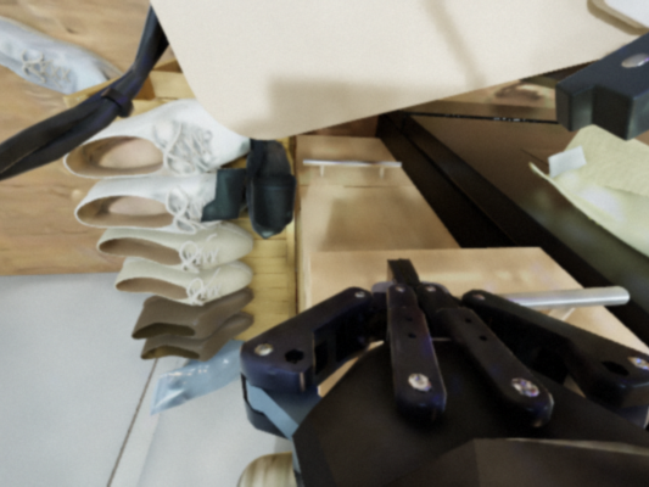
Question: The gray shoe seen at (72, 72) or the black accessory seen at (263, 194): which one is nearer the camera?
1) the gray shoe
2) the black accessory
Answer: 2

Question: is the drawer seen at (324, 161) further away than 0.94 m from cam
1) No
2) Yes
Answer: 1

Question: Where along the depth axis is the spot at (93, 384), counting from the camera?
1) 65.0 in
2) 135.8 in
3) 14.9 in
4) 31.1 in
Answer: 4

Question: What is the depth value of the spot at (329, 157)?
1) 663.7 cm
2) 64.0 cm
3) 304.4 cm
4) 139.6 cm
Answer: 2

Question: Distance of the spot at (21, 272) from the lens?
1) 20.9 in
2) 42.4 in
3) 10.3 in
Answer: 2

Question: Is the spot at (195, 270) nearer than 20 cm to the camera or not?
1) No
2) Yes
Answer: 1

